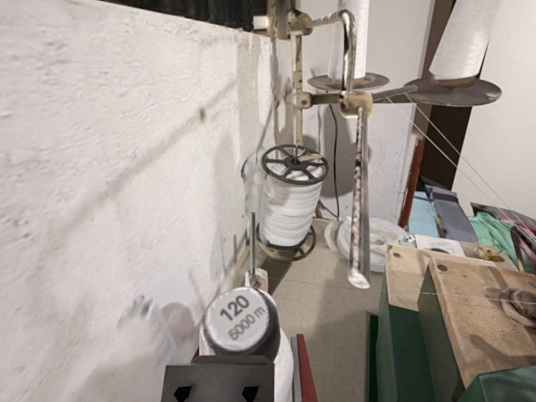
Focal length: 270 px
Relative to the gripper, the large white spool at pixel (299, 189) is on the right.
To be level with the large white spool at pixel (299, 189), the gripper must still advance 27.8 cm.
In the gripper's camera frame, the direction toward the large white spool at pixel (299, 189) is up.
